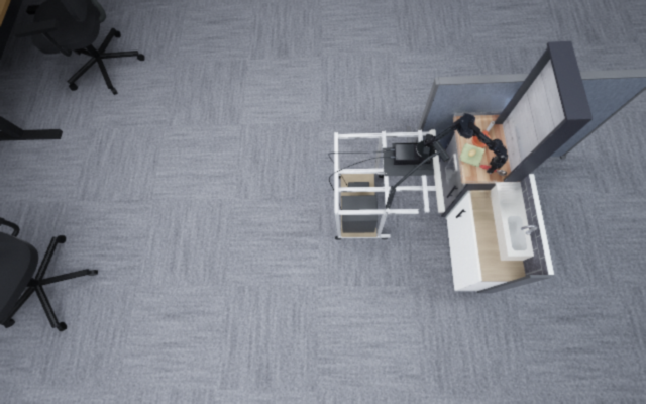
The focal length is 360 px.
Which is closest to the camera between the green towel at (x=478, y=157) and the point at (x=276, y=312)? Answer in a sentence. Of the green towel at (x=478, y=157) and the point at (x=276, y=312), nearest the camera position is the green towel at (x=478, y=157).
how far is it the white cupboard at (x=460, y=253) to the green towel at (x=478, y=157)
Answer in a sentence. The 3D distance between the white cupboard at (x=460, y=253) and the green towel at (x=478, y=157) comes to 0.56 m.
The point at (x=314, y=249) to the point at (x=643, y=301), how far? Reply in plain English. Straight-line distance, the point at (x=314, y=249) to the point at (x=643, y=301): 1.98 m.
Tell me how far into the scene the white cupboard at (x=460, y=253) sits, measured from the camera. Answer in a sentence. The camera is separated from the white cupboard at (x=460, y=253) by 2.07 m.
Roughly how far is the point at (x=301, y=205) from the point at (x=276, y=312) in the actual scene? Answer in a sentence. Measured in 3D, the distance from the point at (x=301, y=205) to the point at (x=276, y=312) is 0.72 m.
please estimate depth for the point at (x=314, y=249)
Answer in a sentence. The z-distance from the camera to the point at (x=314, y=249) is 2.38 m.
The point at (x=467, y=399) to the point at (x=326, y=295), how far? Answer in a sentence. The estimated distance from the point at (x=326, y=295) to the point at (x=467, y=399) is 0.98 m.
